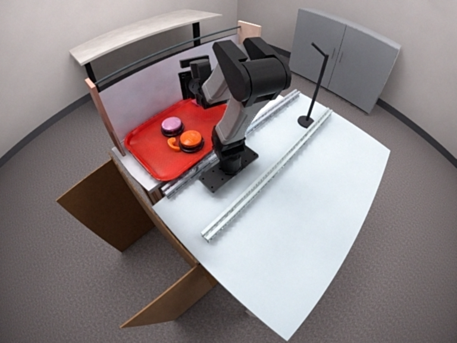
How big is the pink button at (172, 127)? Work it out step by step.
True size: about 8.3 cm
Endpoints: (161, 127), (184, 127)
Apparent size = 184 - 161 = 23 px
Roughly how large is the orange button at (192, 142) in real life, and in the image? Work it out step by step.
True size: about 8.5 cm
Endpoints: (179, 142), (204, 142)
Apparent size = 204 - 179 = 25 px
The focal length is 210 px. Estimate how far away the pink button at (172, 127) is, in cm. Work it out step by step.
Depth = focal length * true size / apparent size = 210 * 8.3 / 23 = 75.8 cm
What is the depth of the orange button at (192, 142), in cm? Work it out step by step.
Depth = focal length * true size / apparent size = 210 * 8.5 / 25 = 71.4 cm
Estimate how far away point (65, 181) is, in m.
1.487
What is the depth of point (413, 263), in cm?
109.1
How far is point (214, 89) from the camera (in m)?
0.464
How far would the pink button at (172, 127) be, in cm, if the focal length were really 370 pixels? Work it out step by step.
Depth = focal length * true size / apparent size = 370 * 8.3 / 23 = 133.5 cm
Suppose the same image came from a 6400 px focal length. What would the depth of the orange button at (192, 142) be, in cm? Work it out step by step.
Depth = focal length * true size / apparent size = 6400 * 8.5 / 25 = 2176.0 cm
